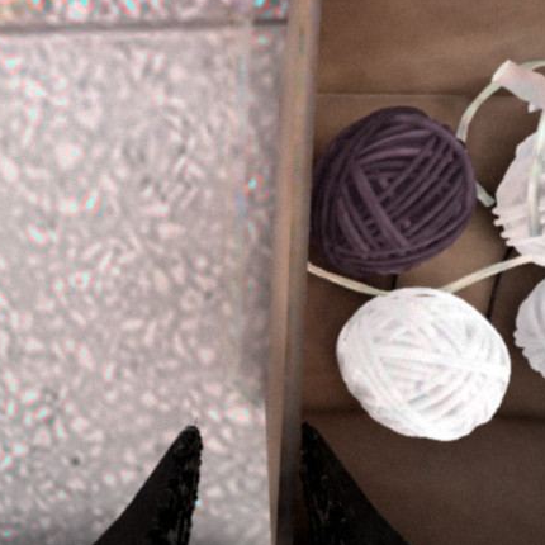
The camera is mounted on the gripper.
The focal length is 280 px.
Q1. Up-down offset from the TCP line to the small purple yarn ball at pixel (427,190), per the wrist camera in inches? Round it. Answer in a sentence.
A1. The gripper's vertical error to the small purple yarn ball at pixel (427,190), expressed in its own frame, is 3 inches up.

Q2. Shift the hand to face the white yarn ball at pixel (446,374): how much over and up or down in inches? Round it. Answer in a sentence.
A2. The in-plane displacement between the gripper axis and the white yarn ball at pixel (446,374) amounts to 3 inches right and 0 inches up.

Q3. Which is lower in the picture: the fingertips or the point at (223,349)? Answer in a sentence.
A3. The fingertips are lower in the picture.

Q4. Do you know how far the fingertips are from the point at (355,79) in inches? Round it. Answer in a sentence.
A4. The distance from the fingertips to the point at (355,79) is 7 inches.

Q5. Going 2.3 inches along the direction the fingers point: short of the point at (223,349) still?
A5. yes

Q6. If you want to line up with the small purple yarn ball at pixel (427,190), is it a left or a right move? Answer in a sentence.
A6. To reach the small purple yarn ball at pixel (427,190), the hand has to go right.

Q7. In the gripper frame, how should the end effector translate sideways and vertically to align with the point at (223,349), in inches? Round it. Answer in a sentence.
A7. The sideways and vertical offset from the gripper's axis to the point at (223,349) is 1 inch left and 1 inch down.

